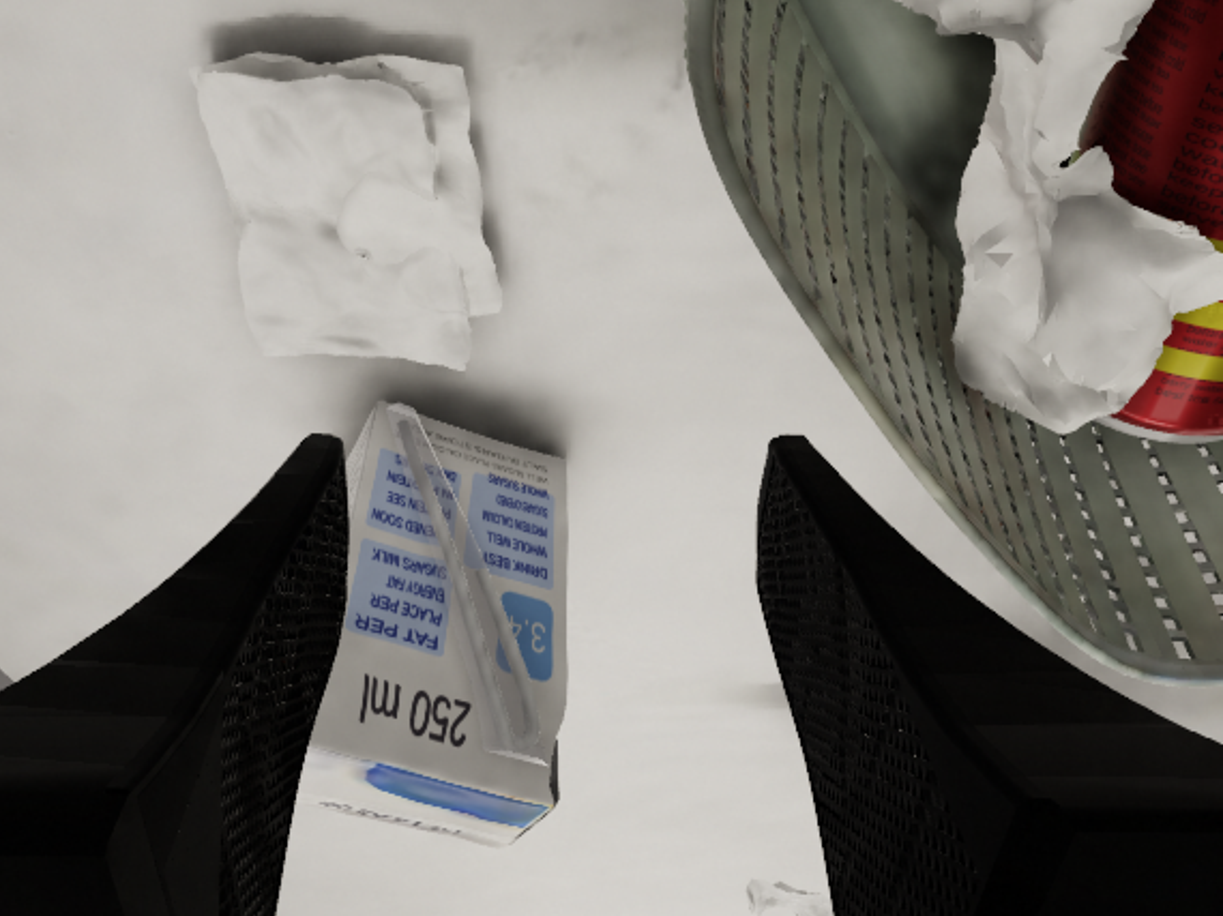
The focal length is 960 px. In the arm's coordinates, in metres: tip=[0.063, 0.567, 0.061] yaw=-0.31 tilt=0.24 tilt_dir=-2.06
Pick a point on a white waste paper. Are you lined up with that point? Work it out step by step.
White waste paper: pixel (342, 247)
Going straight down, the gripper lands at: (567, 96)
Error right in the picture ≈ -0.055 m
Error up in the picture ≈ -0.038 m
Picture right, in the arm's axes = (cos(yaw), sin(yaw)) = (cos(-0.31), sin(-0.31)) = (0.952, -0.305)
Picture up, in the arm's axes = (-sin(yaw), cos(yaw)) = (0.305, 0.952)
Move = error right × picture right + error up × picture up = -0.055 × (0.952, -0.305) + (-0.038) × (0.305, 0.952) = (-0.064, -0.019) m
Target = tip + move = (0.063, 0.567) + (-0.064, -0.019) = (-0.001, 0.548) m
Distance to move = √((-0.064)² + (-0.019)²) = 0.067 m
Lined up (within 0.02 m)? 0.067 ≥ 0.02, so no
